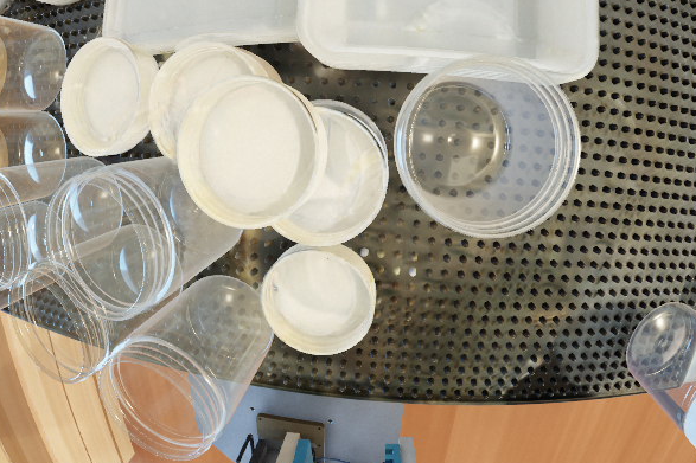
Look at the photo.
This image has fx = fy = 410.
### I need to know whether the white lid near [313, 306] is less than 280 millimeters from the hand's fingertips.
yes

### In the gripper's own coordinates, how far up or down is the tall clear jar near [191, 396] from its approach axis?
10 millimeters down

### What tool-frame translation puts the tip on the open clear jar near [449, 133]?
42 millimeters to the right; 83 millimeters up; 126 millimeters forward

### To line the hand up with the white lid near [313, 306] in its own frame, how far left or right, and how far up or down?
32 millimeters to the left; 14 millimeters down

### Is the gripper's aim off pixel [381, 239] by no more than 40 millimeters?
yes

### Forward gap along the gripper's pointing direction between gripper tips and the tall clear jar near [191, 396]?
around 33 millimeters

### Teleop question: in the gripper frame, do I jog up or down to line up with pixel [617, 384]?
down

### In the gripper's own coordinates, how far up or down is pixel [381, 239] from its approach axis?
25 millimeters up

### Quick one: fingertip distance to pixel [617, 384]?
around 233 millimeters

